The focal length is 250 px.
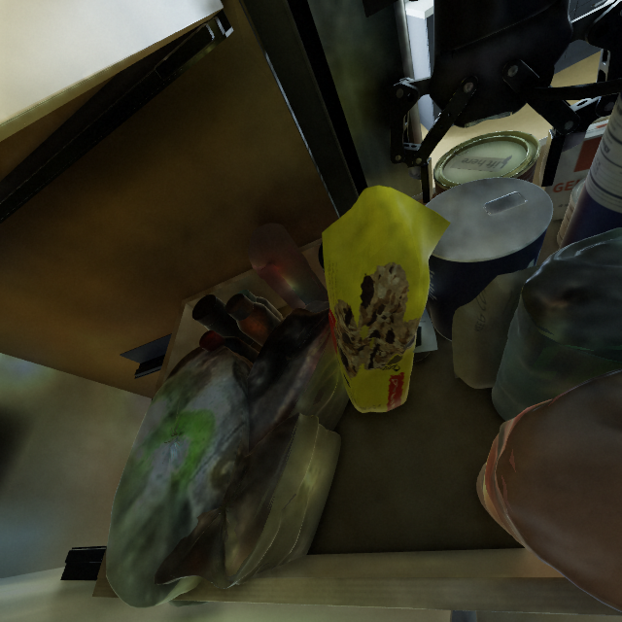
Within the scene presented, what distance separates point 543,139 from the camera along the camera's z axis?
0.26 meters

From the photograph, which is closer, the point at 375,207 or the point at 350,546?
the point at 375,207

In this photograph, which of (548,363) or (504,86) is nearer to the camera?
(548,363)

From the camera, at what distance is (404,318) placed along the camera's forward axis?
0.527 feet

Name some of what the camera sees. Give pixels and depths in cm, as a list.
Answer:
- food bag (225,539): 16.6 cm
- plastic bag (173,477): 20.3 cm
- yellow bag (383,250): 14.2 cm

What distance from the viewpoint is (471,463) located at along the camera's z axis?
217 millimetres

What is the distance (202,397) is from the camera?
0.24 m

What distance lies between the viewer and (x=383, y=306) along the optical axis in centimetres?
15.7

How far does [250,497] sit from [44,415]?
640 millimetres

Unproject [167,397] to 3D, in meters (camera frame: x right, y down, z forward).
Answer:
(-0.150, 0.091, 0.267)

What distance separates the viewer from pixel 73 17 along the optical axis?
51 mm

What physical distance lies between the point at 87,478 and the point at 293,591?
67.0 cm

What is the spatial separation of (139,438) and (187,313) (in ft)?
0.63

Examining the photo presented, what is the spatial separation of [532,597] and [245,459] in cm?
17.4

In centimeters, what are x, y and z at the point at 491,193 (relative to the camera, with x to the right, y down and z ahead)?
(13.3, -8.7, 18.8)

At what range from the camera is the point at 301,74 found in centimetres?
23.2

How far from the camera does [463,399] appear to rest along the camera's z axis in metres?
0.24

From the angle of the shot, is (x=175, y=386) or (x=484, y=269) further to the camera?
(x=175, y=386)
